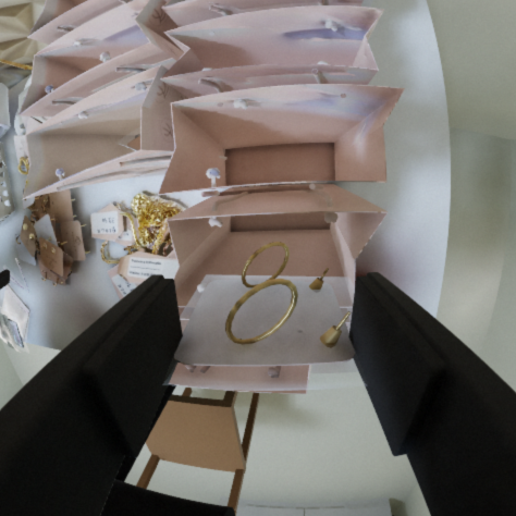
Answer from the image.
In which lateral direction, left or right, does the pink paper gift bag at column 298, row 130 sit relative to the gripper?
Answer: It's right for the pink paper gift bag at column 298, row 130.
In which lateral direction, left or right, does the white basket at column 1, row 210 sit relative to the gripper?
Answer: It's left for the white basket at column 1, row 210.
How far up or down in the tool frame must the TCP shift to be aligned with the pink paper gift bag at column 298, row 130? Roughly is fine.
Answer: The up/down move of the end effector in its own frame that lines it up with the pink paper gift bag at column 298, row 130 is 8 centimetres up.
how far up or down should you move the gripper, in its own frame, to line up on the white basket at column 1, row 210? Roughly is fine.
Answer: The TCP, moving up or down in gripper coordinates to center on the white basket at column 1, row 210, needs to go 3 centimetres up.
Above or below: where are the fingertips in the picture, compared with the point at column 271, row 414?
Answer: In the picture, the fingertips are above the point at column 271, row 414.
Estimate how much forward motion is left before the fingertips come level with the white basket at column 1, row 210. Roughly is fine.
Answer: That'd be 21 centimetres.
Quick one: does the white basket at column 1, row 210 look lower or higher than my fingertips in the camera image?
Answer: In the camera image, the white basket at column 1, row 210 appears higher than the fingertips.
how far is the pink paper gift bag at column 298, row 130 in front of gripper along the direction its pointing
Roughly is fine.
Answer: Approx. 15 centimetres.
